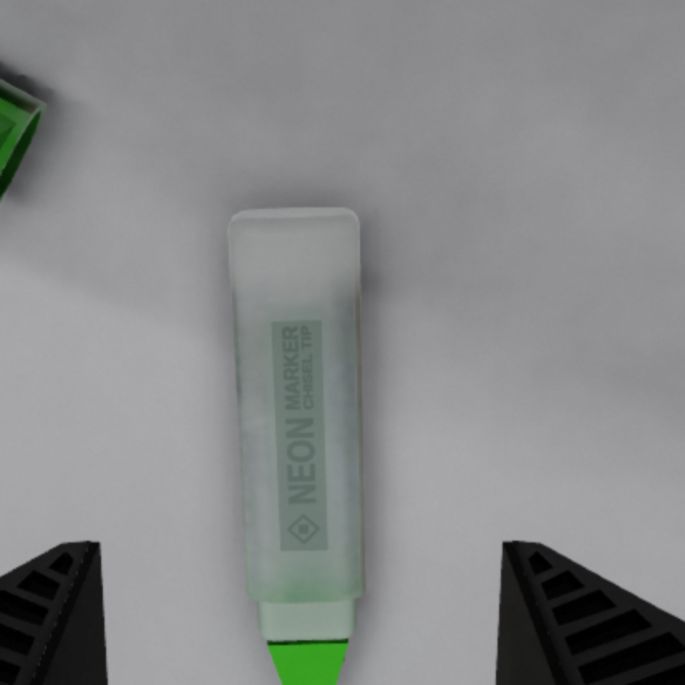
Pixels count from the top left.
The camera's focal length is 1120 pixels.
The scene depth at the highlighter pen at (287,282) is 198 mm.
Measured from the camera, pixel (475,150) is 207 mm away.
The highlighter pen at (287,282) lies at a distance from pixel (78,641) of about 92 mm.
Measured point to point, pixel (267,163) and pixel (29,506) are 85 mm apart.
The camera is separated from pixel (196,287) by 213 mm.
In the real scene, pixel (342,591) and pixel (475,150) are separated by 87 mm, point to point.
The range from the camera to pixel (267,163) is 206 mm.
